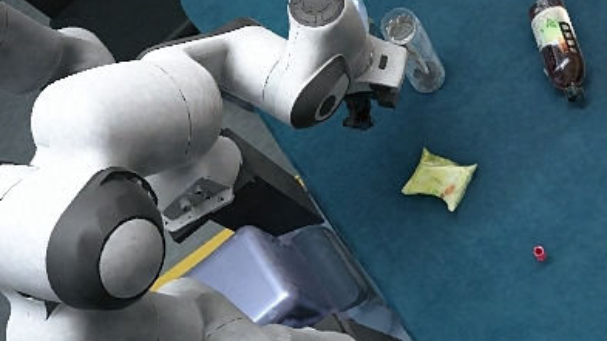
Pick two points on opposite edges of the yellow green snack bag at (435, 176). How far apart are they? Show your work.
Actual span ≈ 9.9 cm
Endpoints: (415, 169), (466, 188)
Apparent span = √((466 - 415)² + (188 - 169)²) = 54 px
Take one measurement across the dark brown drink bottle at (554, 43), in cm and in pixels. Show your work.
Actual span ≈ 6.3 cm
Endpoints: (539, 49), (575, 37)
Apparent span = √((575 - 539)² + (49 - 37)²) = 38 px
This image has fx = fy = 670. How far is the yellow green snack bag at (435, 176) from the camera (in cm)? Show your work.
Distance = focal length · actual span / apparent span = 670 · 9.9 / 54 = 122.8 cm
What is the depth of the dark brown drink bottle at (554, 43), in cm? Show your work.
Distance = focal length · actual span / apparent span = 670 · 6.3 / 38 = 111.1 cm
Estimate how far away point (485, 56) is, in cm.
124.1
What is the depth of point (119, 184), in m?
0.547
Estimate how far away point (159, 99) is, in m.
0.608
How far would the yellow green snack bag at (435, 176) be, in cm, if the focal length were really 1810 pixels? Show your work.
Distance = focal length · actual span / apparent span = 1810 · 9.9 / 54 = 331.8 cm
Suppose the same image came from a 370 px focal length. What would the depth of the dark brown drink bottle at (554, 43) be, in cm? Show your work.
Distance = focal length · actual span / apparent span = 370 · 6.3 / 38 = 61.3 cm
